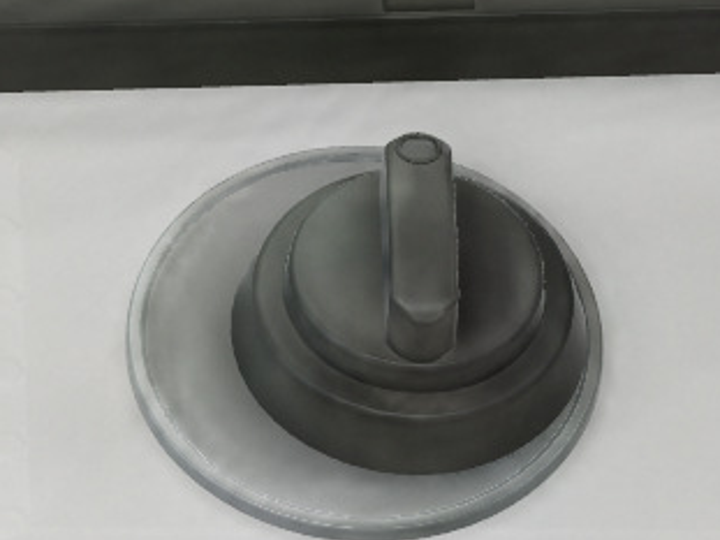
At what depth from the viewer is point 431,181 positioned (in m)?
0.474

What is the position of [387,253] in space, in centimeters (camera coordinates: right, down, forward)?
(0.3, -0.2, 47.1)

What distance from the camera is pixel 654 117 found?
1.672 ft

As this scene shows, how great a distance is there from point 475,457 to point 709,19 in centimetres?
6.1

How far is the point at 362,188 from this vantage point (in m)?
0.484

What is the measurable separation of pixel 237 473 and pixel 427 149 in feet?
0.125

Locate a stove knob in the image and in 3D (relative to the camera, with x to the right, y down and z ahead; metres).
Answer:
(478, 346), at (0.012, 0.008, 0.473)

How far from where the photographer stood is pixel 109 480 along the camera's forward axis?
477 millimetres

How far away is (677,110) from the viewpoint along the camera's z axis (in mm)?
510

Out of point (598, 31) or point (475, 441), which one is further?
point (598, 31)

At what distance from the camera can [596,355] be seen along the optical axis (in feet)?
1.597

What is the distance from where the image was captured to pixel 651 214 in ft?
1.645

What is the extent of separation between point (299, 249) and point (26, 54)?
4.3 cm

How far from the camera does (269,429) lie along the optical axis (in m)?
0.480

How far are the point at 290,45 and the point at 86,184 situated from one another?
0.087 ft

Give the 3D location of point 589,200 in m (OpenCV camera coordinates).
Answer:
(0.024, -0.007, 0.502)
